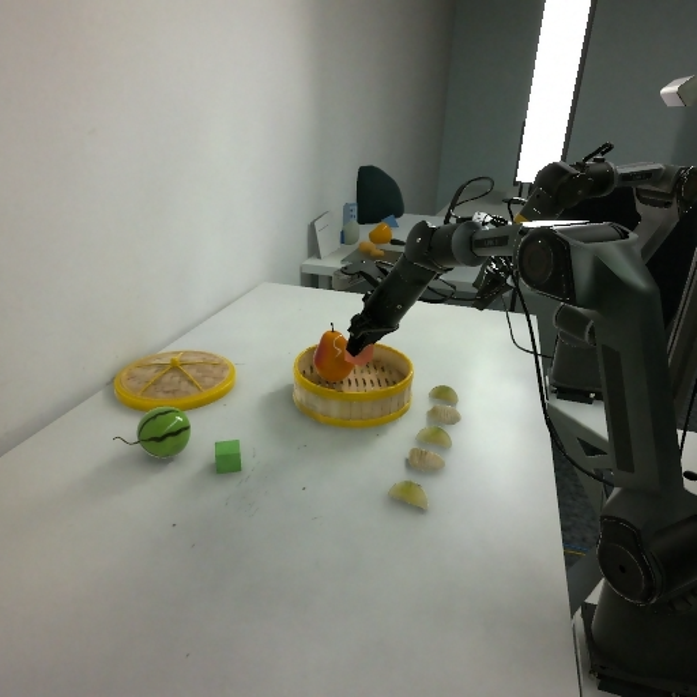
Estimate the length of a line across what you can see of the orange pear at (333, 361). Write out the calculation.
Actual size ≈ 9.2 cm
Endpoints: (324, 333), (339, 381)
Size in pixels = sqrt((339 - 324)^2 + (381 - 333)^2) = 50 px
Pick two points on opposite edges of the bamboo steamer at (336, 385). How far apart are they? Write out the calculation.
Actual size ≈ 20.7 cm
Endpoints: (294, 385), (412, 385)
Size in pixels = 412 - 294 = 118 px
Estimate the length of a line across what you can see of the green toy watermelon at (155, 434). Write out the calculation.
Actual size ≈ 6.9 cm
Endpoints: (142, 417), (171, 455)
Size in pixels = sqrt((171 - 142)^2 + (455 - 417)^2) = 48 px
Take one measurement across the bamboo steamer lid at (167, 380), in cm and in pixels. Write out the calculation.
Actual size ≈ 21.5 cm
Endpoints: (114, 382), (235, 378)
Size in pixels = sqrt((235 - 114)^2 + (382 - 378)^2) = 121 px
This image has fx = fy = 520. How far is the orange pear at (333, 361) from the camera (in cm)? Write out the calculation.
Depth = focal length * actual size / size in pixels = 520 * 9.2 / 50 = 95.7 cm
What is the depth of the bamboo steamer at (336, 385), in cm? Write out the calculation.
Depth = focal length * actual size / size in pixels = 520 * 20.7 / 118 = 91.2 cm
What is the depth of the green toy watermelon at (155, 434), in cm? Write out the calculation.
Depth = focal length * actual size / size in pixels = 520 * 6.9 / 48 = 74.8 cm
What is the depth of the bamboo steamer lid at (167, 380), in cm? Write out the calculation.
Depth = focal length * actual size / size in pixels = 520 * 21.5 / 121 = 92.4 cm
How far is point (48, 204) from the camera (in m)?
0.797
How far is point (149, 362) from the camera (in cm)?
102.0
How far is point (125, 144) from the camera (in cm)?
93.9
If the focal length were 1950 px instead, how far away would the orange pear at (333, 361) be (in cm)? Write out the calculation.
Depth = focal length * actual size / size in pixels = 1950 * 9.2 / 50 = 358.8 cm
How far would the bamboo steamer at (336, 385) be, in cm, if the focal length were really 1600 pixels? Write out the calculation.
Depth = focal length * actual size / size in pixels = 1600 * 20.7 / 118 = 280.7 cm
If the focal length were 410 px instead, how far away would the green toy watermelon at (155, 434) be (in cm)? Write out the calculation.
Depth = focal length * actual size / size in pixels = 410 * 6.9 / 48 = 58.9 cm
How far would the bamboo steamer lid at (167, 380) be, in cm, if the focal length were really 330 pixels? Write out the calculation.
Depth = focal length * actual size / size in pixels = 330 * 21.5 / 121 = 58.6 cm
